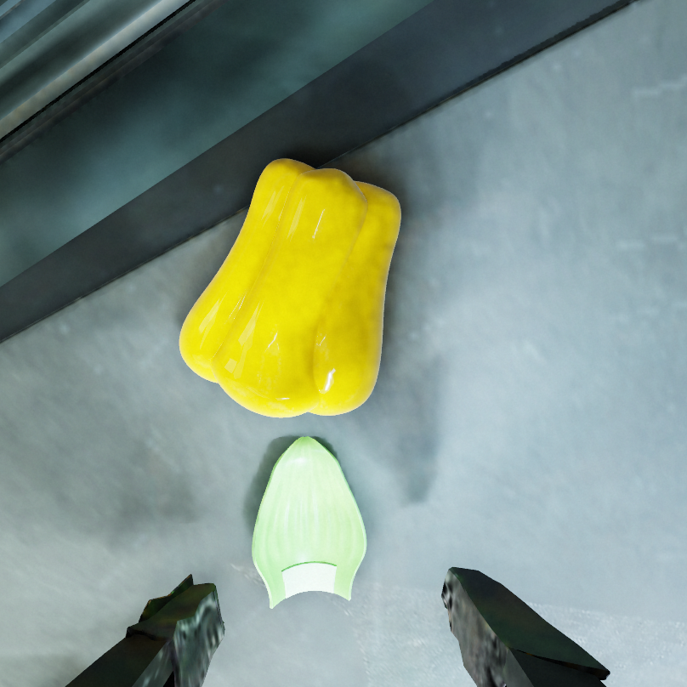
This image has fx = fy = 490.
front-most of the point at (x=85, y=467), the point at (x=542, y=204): the point at (x=542, y=204)
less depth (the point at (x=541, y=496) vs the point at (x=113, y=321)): the point at (x=113, y=321)
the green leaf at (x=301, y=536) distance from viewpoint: 14.9 centimeters
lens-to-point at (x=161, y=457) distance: 14.1 centimeters
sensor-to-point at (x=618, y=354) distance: 13.4 centimeters
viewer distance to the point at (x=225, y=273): 11.1 centimeters
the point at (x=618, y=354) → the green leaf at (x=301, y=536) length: 10.5 centimeters
